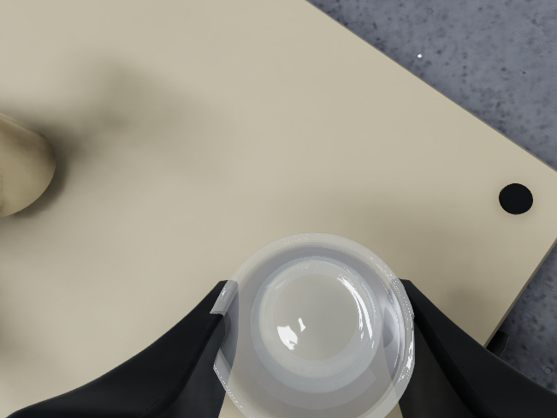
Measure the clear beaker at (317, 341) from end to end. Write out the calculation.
True size ≈ 4.9 cm
Endpoints: (240, 264), (388, 412)
Apparent size = sqrt((388 - 240)^2 + (412 - 264)^2) = 209 px
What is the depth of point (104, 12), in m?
0.209
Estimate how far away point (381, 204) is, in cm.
18.4
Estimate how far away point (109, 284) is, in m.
0.178
